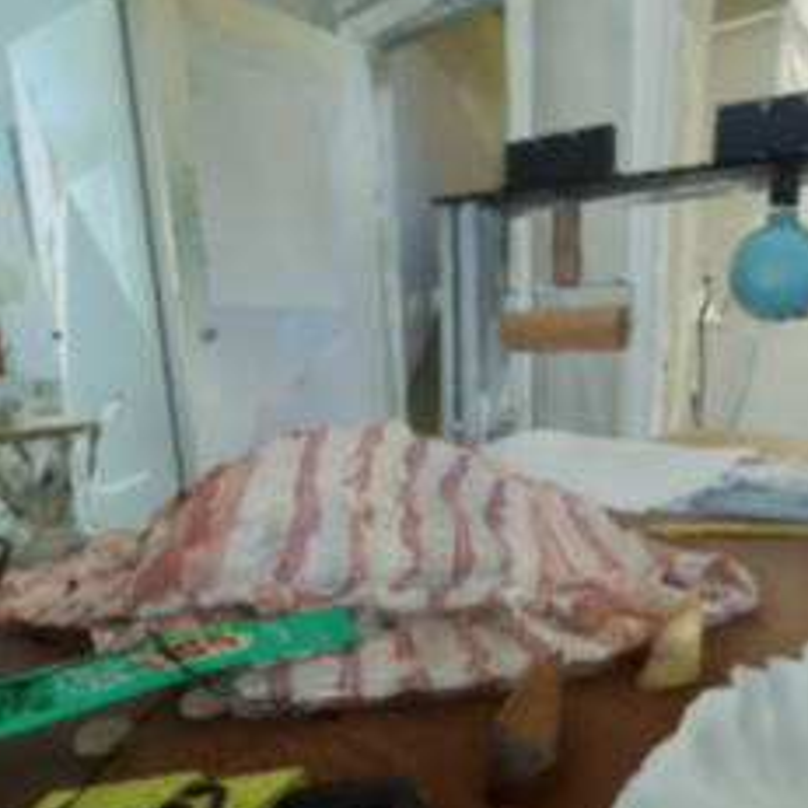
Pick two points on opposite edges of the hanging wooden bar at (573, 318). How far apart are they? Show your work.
Actual size ≈ 11.9 cm
Edges: (503, 326), (632, 313)
Apparent size = √((632 - 503)² + (326 - 313)²) = 130 px
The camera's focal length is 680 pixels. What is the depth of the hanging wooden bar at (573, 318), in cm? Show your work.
Depth = focal length · actual size / apparent size = 680 · 11.9 / 130 = 62.2 cm
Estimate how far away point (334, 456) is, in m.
0.366
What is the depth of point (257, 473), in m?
0.359
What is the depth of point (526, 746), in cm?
22.0
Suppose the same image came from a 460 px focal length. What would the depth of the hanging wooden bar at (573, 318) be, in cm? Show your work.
Depth = focal length · actual size / apparent size = 460 · 11.9 / 130 = 42.1 cm
